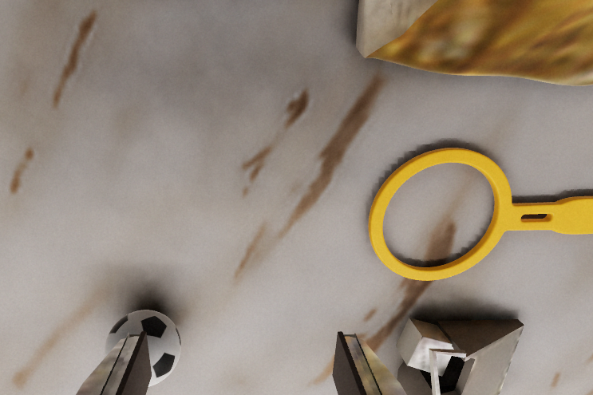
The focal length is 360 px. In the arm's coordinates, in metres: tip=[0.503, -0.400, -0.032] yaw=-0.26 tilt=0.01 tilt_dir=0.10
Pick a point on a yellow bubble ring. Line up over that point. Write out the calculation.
Yellow bubble ring: pixel (587, 211)
Going straight down, the gripper lands at: (241, 277)
Gap right in the image ≈ 0.151 m
Gap up in the image ≈ 0.034 m
Image right, in the arm's axes = (cos(yaw), sin(yaw)) = (cos(-0.26), sin(-0.26)) = (0.966, -0.257)
Image up, in the arm's axes = (-sin(yaw), cos(yaw)) = (0.257, 0.966)
Move = gap right × image right + gap up × image up = 0.151 × (0.966, -0.257) + 0.034 × (0.257, 0.966) = (0.155, -0.006) m
Target = tip + move = (0.503, -0.400) + (0.155, -0.006) = (0.658, -0.406) m
Distance to move = √(0.155² + (-0.006)²) = 0.155 m
Lined up before moving (within 0.02 m)? 0.155 ≥ 0.02, so no
